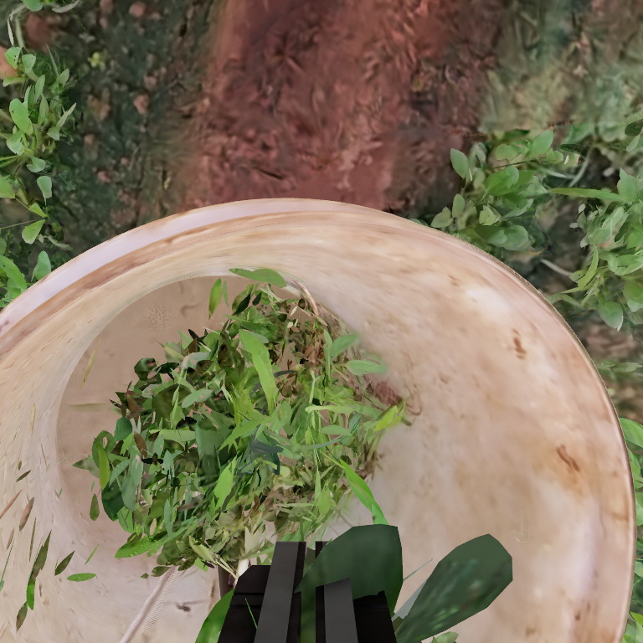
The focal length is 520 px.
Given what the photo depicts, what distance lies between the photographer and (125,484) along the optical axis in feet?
1.105

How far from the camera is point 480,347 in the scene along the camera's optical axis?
241 millimetres

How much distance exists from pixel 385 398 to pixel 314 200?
21.4 centimetres

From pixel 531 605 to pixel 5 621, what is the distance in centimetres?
23.4

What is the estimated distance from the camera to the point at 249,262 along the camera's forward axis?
0.884 ft

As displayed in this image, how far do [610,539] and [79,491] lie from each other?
332 mm

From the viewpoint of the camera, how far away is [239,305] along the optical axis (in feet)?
1.044

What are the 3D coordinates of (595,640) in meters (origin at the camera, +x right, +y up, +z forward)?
(0.113, -0.131, 0.213)

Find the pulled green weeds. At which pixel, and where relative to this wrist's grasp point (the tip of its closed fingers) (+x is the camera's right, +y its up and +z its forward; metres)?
(162, 433), offset (-0.104, -0.015, 0.234)

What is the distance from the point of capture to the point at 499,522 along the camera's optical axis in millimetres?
271

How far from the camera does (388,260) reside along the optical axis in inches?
8.17

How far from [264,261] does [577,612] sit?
0.700 ft

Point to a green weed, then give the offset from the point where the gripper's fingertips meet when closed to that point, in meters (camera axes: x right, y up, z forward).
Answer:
[454,576], offset (0.033, 0.002, 0.007)

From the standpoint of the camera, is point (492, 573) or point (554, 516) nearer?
point (492, 573)

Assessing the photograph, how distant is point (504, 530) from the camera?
26.7 cm

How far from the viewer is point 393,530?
0.105 meters

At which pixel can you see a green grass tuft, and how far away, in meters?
[365,492], 0.334 meters

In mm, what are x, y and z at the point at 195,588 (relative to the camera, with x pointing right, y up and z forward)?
(-86, -183, 353)

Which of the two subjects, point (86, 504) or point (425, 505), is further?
point (86, 504)

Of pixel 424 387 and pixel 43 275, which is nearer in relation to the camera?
pixel 424 387
